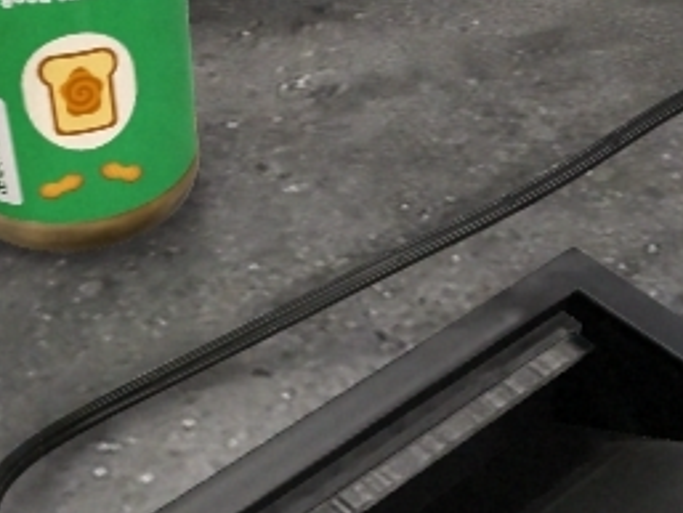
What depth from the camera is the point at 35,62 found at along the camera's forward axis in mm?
365

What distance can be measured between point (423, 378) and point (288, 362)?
36 mm

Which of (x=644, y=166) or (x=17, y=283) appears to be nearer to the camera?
(x=17, y=283)

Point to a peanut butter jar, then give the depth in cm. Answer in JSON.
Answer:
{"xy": [70, 104], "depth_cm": 37.4}

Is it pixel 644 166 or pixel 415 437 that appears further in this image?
pixel 644 166

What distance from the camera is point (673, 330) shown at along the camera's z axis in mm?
387

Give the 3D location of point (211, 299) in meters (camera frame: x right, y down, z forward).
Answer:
(-0.036, 0.012, 0.397)

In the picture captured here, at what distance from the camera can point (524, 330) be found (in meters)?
0.392

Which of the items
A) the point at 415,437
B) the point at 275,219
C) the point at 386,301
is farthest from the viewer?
the point at 275,219

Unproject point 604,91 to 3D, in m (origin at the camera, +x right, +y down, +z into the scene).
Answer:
(0.087, -0.054, 0.476)

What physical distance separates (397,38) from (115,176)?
0.142 m

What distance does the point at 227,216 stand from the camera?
42.4 centimetres

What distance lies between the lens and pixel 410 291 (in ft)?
1.314

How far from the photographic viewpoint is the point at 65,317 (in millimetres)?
391

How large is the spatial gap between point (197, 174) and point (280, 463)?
0.120m

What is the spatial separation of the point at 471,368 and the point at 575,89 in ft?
0.440

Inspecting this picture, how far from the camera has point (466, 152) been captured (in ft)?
1.474

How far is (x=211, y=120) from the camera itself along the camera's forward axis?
0.460 meters
